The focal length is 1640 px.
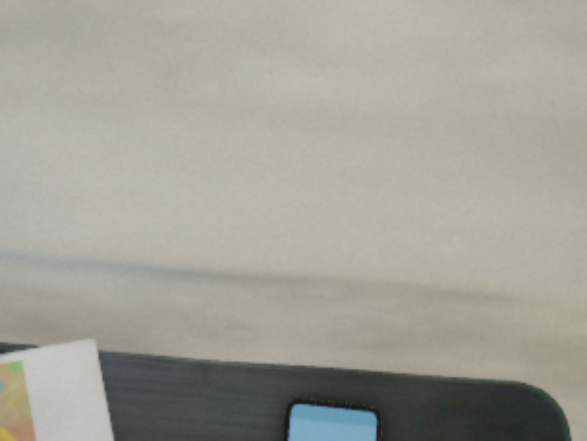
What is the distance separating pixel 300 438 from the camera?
133.9 centimetres

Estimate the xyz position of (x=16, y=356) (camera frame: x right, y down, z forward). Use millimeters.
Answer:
(-227, 112, 1339)

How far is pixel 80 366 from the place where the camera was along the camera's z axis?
1345 millimetres

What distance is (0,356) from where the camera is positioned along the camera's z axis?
4.386ft

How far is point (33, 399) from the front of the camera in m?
1.332

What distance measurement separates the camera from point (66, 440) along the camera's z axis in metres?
1.325

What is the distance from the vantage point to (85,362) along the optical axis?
1347 mm

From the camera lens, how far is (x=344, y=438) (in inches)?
52.87

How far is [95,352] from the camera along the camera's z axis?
1351 millimetres

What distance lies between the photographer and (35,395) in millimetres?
1333

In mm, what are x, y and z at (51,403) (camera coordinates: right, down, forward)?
(-198, 149, 1333)
